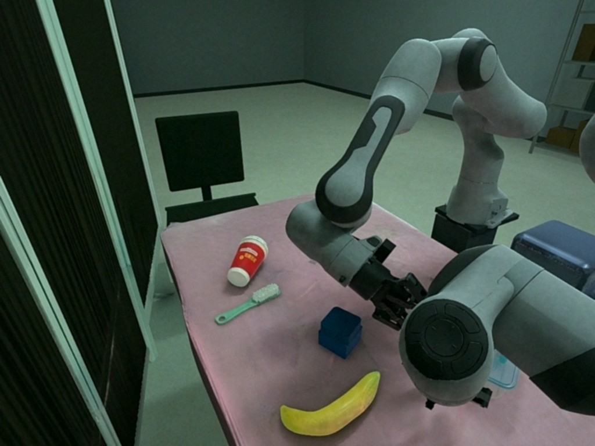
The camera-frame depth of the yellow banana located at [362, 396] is 58cm.
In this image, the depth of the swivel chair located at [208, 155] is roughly 179cm.
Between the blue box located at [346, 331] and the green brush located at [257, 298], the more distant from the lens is the green brush.
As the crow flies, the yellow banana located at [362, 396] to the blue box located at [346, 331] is 12cm.
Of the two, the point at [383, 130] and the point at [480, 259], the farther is the point at [383, 130].
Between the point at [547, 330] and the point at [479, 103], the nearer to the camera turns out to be the point at [547, 330].
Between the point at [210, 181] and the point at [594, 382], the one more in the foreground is the point at [594, 382].
